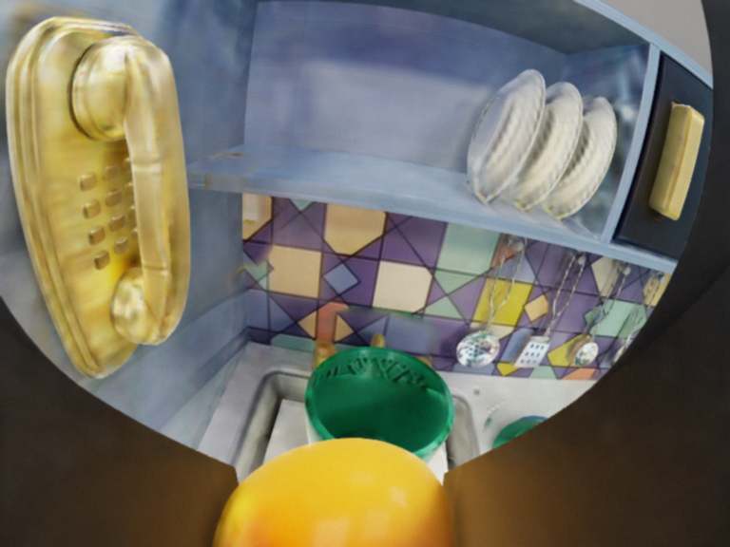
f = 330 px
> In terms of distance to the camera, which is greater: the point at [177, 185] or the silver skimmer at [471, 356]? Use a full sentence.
Measured from the camera, the farther of the point at [177, 185] and the silver skimmer at [471, 356] is the silver skimmer at [471, 356].
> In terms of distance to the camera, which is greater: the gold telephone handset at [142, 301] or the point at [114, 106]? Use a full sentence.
Measured from the camera, the farther of the gold telephone handset at [142, 301] and the point at [114, 106] is the gold telephone handset at [142, 301].
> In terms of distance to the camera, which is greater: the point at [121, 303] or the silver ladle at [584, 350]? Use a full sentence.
Measured from the camera, the farther of the point at [121, 303] and the silver ladle at [584, 350] is the silver ladle at [584, 350].
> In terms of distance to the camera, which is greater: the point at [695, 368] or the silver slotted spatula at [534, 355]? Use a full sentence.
Measured from the camera, the farther of the point at [695, 368] and the silver slotted spatula at [534, 355] is the silver slotted spatula at [534, 355].
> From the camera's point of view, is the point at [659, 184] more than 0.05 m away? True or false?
True
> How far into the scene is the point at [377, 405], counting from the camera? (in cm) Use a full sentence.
Looking through the camera, the point at [377, 405] is about 26.6 cm away.
